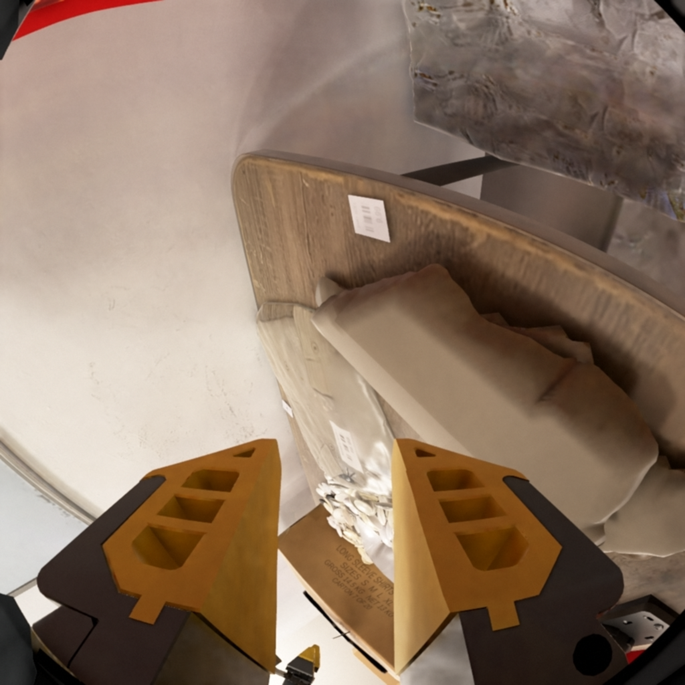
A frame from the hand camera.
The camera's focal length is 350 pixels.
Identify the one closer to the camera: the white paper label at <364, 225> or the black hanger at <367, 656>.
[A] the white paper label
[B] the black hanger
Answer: A
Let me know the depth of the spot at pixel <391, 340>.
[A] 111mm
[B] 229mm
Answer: B
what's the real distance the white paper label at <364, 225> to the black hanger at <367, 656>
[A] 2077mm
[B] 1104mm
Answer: B
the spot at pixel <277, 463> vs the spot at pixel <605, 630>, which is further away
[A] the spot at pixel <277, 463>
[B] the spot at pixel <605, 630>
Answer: A
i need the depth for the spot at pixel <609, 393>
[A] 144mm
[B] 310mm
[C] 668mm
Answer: A
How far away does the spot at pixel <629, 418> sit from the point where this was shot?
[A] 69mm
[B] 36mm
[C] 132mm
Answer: C
